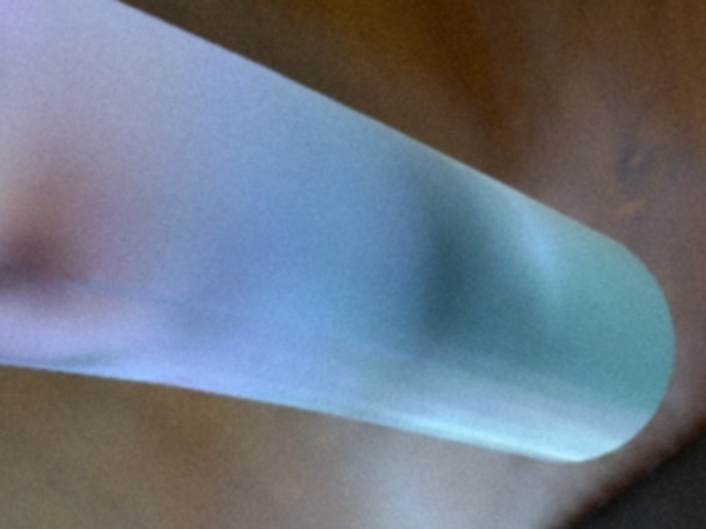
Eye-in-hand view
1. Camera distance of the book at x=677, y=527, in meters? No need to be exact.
0.27 m
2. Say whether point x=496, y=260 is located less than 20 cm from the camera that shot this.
yes
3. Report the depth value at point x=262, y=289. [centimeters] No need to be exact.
10 cm
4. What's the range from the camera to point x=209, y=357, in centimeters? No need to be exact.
11 cm
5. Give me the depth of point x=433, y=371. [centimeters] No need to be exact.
12 cm
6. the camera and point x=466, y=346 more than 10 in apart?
no
